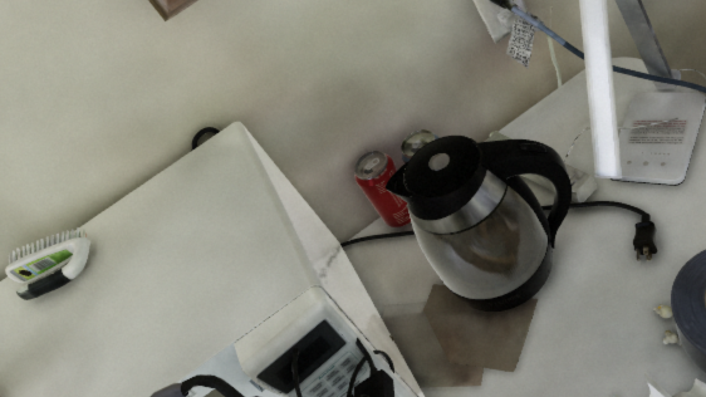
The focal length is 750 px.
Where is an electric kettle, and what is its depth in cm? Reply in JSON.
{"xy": [464, 234], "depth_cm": 90.5}
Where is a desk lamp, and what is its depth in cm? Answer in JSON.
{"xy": [662, 163], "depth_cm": 104.4}
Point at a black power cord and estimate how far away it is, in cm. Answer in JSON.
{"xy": [648, 245], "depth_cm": 94.9}
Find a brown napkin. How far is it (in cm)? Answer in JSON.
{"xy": [465, 331], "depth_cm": 99.9}
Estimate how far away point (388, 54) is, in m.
1.116
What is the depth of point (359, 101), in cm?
113.0
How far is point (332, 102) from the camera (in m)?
1.111
